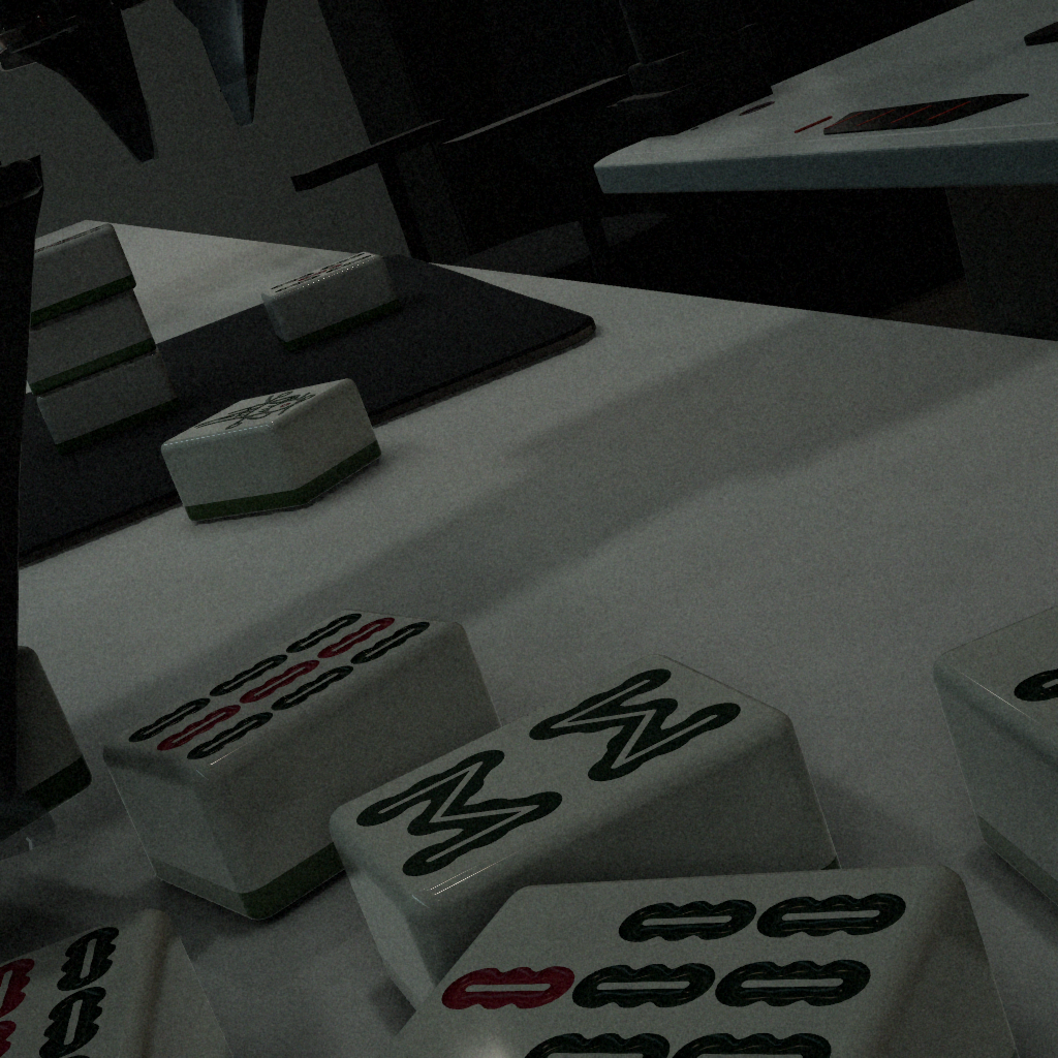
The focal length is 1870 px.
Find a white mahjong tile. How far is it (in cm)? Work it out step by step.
Pixel: (327, 291)
Opposite edges: (271, 324), (390, 277)
Size in pixels = √((390 - 271)² + (324 - 277)²) = 128 px
Physical size ≈ 4.7 cm
Distance from the camera = focal length · physical size / size in pixels = 1870 · 4.7 / 128 = 68.7 cm
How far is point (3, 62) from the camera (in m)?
0.981
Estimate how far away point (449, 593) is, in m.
0.345
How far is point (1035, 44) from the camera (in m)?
0.795
